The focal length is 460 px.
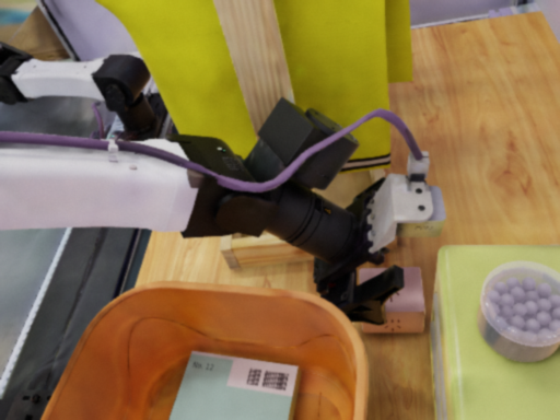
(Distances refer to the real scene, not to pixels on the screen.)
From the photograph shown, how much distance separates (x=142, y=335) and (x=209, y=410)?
0.109 metres

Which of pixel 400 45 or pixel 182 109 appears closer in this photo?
pixel 400 45

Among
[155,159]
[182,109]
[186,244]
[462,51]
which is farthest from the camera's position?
[462,51]

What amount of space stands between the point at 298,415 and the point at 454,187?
393mm

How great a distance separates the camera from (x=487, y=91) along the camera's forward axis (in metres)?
0.792

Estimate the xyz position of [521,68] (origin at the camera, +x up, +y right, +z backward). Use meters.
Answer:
(0.251, 0.428, -0.812)

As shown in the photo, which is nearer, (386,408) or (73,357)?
(73,357)

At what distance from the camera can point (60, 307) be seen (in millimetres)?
676

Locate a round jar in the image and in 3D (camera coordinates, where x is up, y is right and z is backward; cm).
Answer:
(486, 328), at (-8.5, 14.8, -32.9)

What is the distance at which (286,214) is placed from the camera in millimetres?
415

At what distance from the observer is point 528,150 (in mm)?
692

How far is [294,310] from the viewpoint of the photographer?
0.439 m

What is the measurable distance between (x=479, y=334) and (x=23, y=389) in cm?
57.1

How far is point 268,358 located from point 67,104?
80.9 centimetres

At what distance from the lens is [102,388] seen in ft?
1.506

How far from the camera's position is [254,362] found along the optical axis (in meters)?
0.519

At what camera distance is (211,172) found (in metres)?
0.341

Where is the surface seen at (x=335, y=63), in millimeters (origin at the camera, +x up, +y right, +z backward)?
(145, 55, -456)
